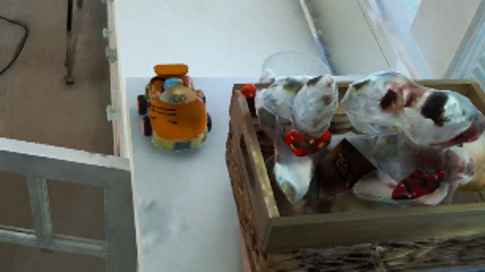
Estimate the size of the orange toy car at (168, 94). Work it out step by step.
Actual span ≈ 12.8 cm
Opposite edges: (161, 64), (183, 150)
Apparent span = sqrt((183 - 161)^2 + (150 - 64)^2) = 89 px
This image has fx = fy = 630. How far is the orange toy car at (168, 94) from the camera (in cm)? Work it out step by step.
Depth = focal length * actual span / apparent span = 630 * 12.8 / 89 = 90.6 cm
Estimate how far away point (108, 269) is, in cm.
120.8
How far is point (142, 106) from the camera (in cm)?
88.4
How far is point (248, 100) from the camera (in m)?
0.71
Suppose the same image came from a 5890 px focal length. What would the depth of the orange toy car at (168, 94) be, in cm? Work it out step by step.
Depth = focal length * actual span / apparent span = 5890 * 12.8 / 89 = 847.1 cm
